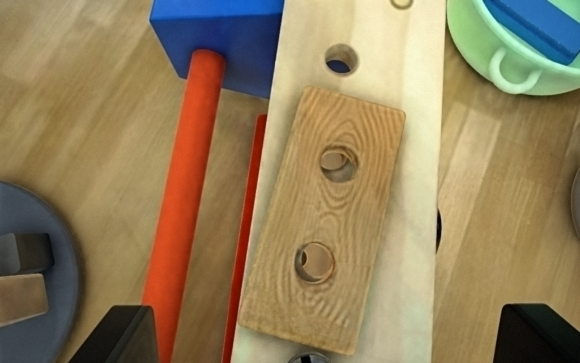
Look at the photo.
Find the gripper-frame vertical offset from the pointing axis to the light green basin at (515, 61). 6.5 centimetres up
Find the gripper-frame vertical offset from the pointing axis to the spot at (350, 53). 6.2 centimetres up
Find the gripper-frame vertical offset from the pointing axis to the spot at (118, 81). 5.2 centimetres up
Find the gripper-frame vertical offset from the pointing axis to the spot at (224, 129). 1.8 centimetres up
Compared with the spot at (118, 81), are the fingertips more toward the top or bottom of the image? bottom
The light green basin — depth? 23.9 centimetres
